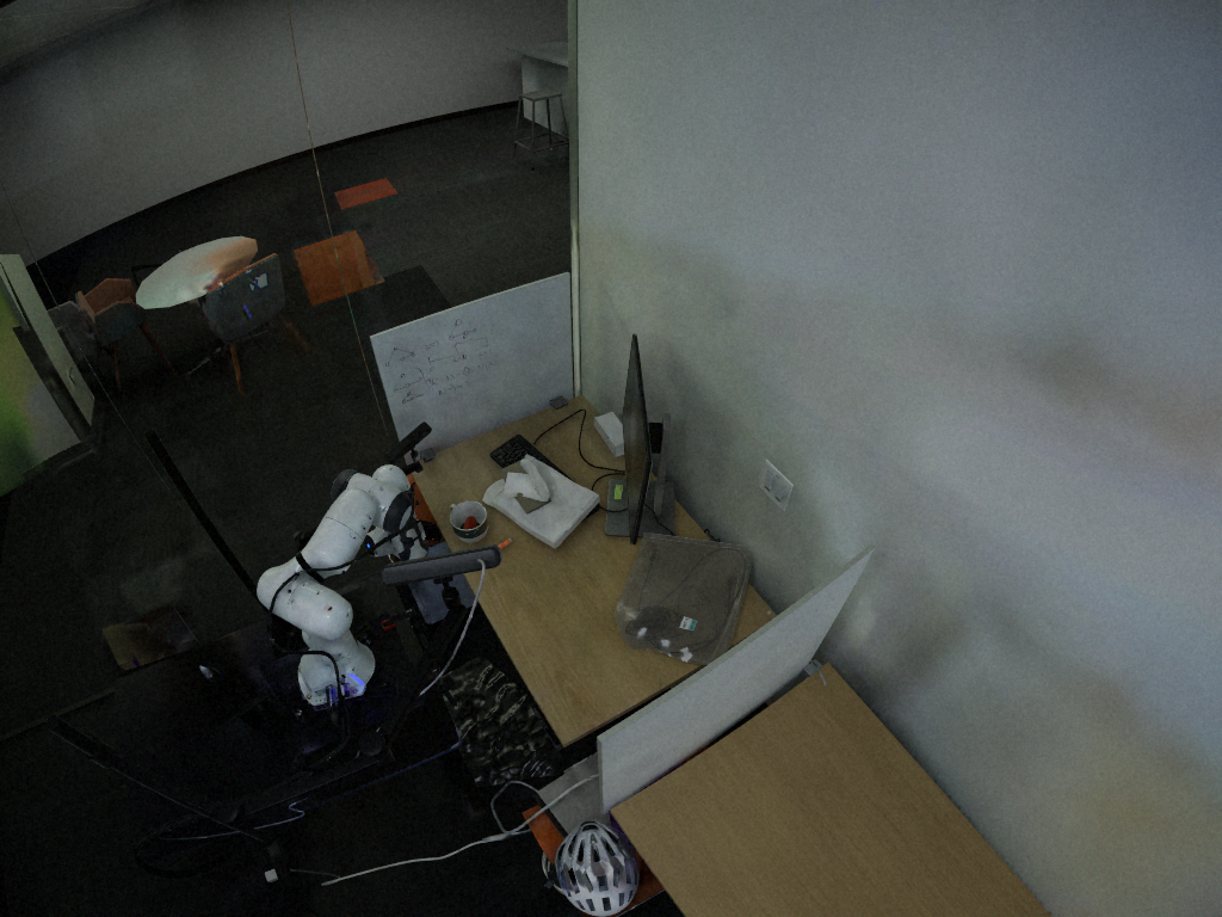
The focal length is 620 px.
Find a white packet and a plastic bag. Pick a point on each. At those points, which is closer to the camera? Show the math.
White packet: pixel (525, 481), depth ≈ 204.8 cm
Plastic bag: pixel (685, 609), depth ≈ 175.2 cm
Depths: 175.2 < 204.8
Closer: plastic bag
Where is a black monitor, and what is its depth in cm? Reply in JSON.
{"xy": [636, 466], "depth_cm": 168.0}
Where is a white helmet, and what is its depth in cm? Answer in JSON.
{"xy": [598, 875], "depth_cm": 127.8}
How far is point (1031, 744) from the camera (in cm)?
107.2
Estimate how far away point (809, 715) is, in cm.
153.0
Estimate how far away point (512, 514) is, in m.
1.983
